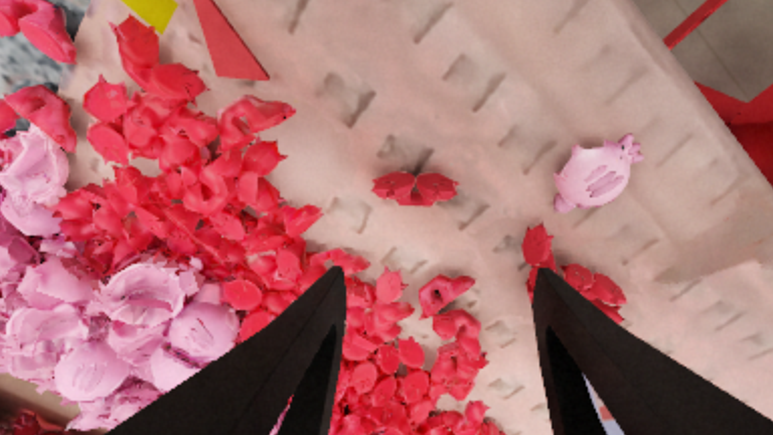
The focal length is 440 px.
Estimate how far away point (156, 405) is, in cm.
6.1
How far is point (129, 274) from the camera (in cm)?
18.3
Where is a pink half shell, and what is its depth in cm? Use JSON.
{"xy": [45, 170], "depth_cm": 19.3}
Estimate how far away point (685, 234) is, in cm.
19.7
